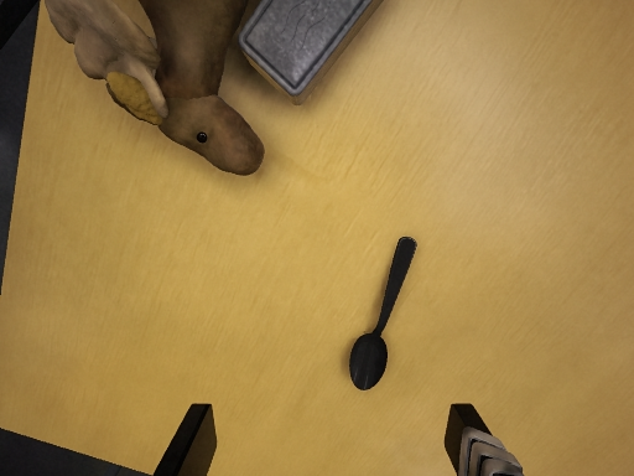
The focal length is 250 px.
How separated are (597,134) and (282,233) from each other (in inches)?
10.25

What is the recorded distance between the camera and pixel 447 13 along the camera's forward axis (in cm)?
17.1

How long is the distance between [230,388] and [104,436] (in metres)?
0.166

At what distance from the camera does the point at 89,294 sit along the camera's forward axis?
9.14 inches

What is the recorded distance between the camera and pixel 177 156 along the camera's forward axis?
0.650 ft

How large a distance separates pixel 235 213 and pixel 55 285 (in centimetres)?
18.7

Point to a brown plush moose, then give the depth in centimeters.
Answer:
(146, 78), 13.2 centimeters

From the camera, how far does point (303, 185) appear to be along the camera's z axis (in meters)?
0.204

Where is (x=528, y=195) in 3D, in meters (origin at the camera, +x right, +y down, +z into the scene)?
(0.175, -0.035, 0.205)

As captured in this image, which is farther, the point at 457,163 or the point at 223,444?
the point at 223,444

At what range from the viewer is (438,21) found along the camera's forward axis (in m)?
0.173

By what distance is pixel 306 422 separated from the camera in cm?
27.5

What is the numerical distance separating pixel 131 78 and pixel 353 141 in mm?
142

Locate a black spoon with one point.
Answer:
(368, 376)

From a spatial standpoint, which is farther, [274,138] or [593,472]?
[593,472]

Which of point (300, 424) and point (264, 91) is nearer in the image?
point (264, 91)

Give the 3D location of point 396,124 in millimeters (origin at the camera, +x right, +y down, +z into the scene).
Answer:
(62, -87, 191)

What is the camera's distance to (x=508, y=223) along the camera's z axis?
0.212 meters

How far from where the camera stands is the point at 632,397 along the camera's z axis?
0.264m
